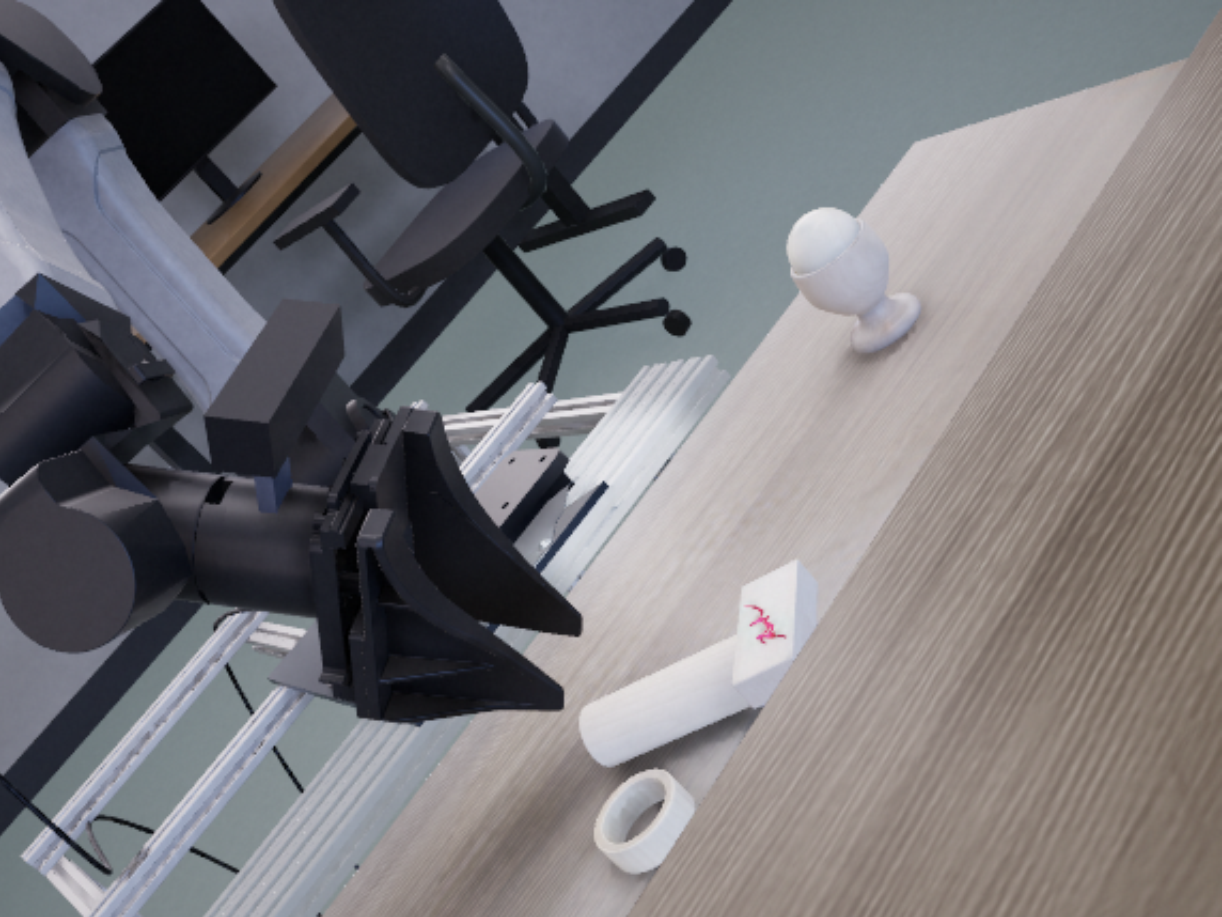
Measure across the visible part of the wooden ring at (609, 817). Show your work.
Physical size ≈ 4.2 cm
Edges: (608, 857), (681, 784)
Apparent size = √((681 - 608)² + (857 - 784)²) = 103 px
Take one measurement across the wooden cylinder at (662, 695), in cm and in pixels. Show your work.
Physical size ≈ 2.9 cm
Edges: (652, 673), (681, 735)
Apparent size = √((681 - 652)² + (735 - 673)²) = 68 px
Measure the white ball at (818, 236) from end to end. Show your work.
Physical size ≈ 3.8 cm
Edges: (791, 264), (844, 211)
Apparent size = √((844 - 791)² + (264 - 211)²) = 75 px
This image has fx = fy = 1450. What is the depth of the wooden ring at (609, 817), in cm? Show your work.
Depth = focal length · physical size / apparent size = 1450 · 4.2 / 103 = 59.1 cm
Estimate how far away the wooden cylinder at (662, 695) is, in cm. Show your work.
Depth = focal length · physical size / apparent size = 1450 · 2.9 / 68 = 61.8 cm
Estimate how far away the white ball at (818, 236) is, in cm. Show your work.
Depth = focal length · physical size / apparent size = 1450 · 3.8 / 75 = 73.5 cm
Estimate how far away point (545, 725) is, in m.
0.73
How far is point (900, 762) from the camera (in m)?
0.33
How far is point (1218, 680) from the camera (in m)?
0.29
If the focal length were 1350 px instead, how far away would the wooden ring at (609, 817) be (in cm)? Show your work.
Depth = focal length · physical size / apparent size = 1350 · 4.2 / 103 = 55.0 cm
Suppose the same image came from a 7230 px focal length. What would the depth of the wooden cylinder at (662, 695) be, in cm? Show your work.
Depth = focal length · physical size / apparent size = 7230 · 2.9 / 68 = 308.3 cm
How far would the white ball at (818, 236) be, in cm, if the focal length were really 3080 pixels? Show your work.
Depth = focal length · physical size / apparent size = 3080 · 3.8 / 75 = 156.1 cm
